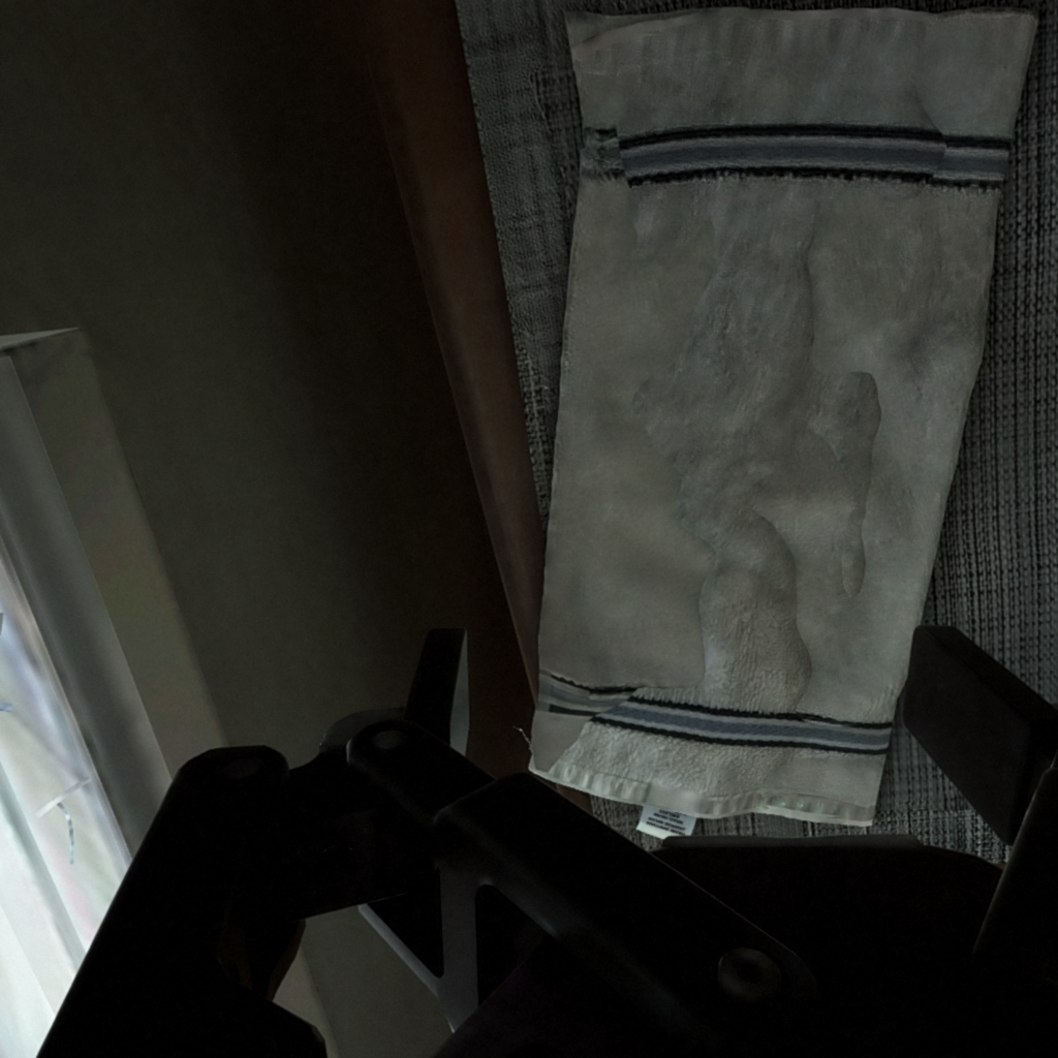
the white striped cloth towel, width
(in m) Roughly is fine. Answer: approximately 0.15m
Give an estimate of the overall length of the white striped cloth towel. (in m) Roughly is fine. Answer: approximately 0.32m
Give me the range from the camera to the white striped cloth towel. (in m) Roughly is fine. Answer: approximately 0.35m
